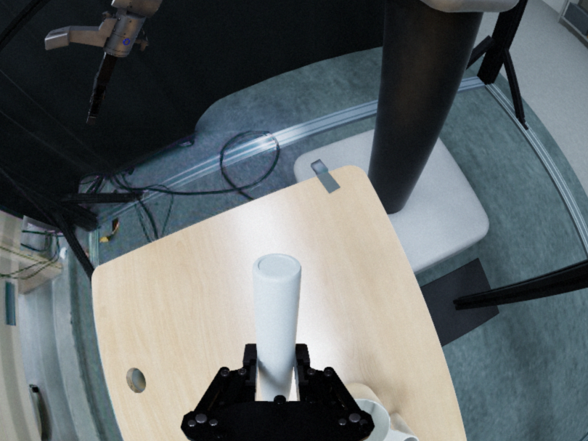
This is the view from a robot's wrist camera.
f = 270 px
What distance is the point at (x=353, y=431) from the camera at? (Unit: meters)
0.096
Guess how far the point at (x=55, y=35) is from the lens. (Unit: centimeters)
25.0
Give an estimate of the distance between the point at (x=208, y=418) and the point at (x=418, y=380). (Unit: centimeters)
33.9
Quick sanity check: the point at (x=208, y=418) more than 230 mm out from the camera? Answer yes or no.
no
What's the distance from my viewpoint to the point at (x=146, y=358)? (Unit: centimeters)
38.4
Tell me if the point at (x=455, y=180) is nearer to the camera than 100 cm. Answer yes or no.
yes
